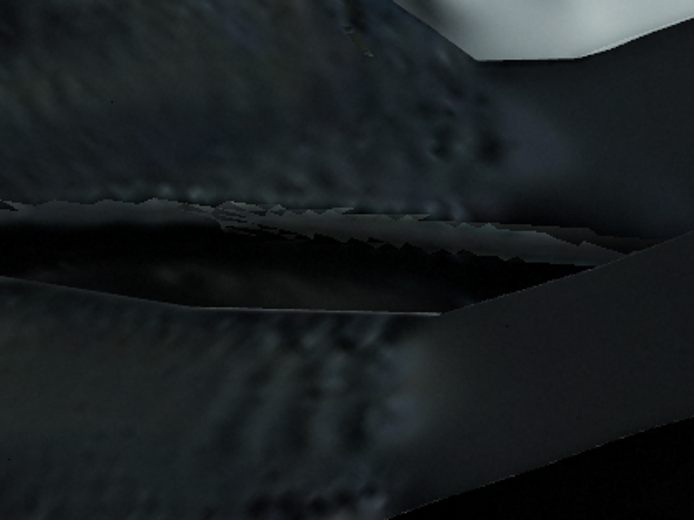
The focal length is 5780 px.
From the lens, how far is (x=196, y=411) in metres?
1.186

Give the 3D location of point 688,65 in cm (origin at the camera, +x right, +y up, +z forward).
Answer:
(7.4, 4.2, 125.6)

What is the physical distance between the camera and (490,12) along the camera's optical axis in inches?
49.09

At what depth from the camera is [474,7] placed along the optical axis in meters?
1.247

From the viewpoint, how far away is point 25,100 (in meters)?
1.224

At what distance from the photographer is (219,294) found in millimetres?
1216

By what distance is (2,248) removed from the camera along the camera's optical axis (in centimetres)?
121.7

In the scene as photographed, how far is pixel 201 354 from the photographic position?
119.4cm

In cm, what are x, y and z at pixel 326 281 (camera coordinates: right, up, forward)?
(-0.4, -0.5, 122.6)

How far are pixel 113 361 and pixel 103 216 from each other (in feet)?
0.132

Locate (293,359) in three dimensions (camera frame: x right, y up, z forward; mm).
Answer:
(-11, -21, 1196)

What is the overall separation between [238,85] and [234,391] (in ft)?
0.255

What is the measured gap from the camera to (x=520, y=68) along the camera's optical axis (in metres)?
1.247

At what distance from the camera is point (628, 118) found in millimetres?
1246
